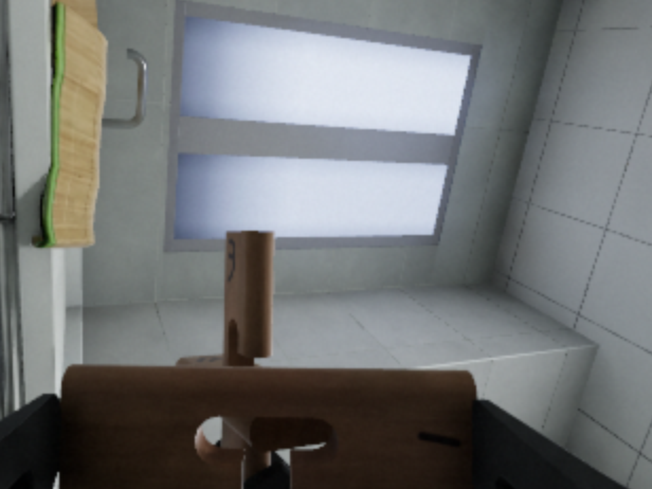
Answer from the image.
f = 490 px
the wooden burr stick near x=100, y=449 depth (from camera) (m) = 0.10
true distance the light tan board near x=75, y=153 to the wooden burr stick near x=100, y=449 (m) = 0.79
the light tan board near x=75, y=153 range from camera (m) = 0.77
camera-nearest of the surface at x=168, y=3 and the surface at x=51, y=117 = surface at x=51, y=117
